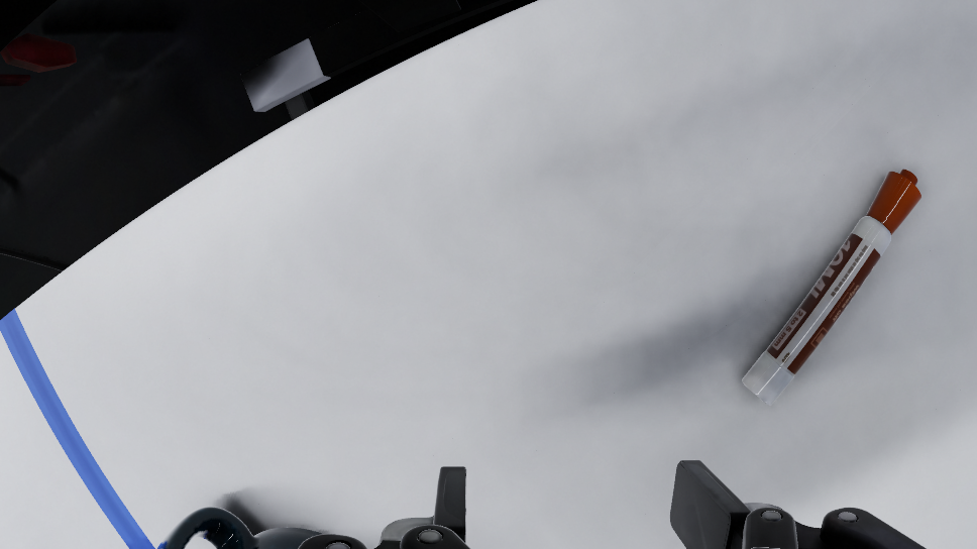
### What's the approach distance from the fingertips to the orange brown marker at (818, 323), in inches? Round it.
Estimated 2 inches.

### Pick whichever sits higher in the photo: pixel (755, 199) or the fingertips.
In the photo, pixel (755, 199) appears higher than the fingertips.

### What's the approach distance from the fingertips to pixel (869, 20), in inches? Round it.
Estimated 2 inches.

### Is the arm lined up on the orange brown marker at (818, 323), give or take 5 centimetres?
No.

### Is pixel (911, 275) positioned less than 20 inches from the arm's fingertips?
Yes.

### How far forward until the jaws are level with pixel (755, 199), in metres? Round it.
That'd be 0.07 metres.

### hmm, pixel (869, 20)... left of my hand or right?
It's right for pixel (869, 20).

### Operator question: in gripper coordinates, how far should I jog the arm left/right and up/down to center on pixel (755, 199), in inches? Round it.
The gripper should go 4 inches to the right and 4 inches up.

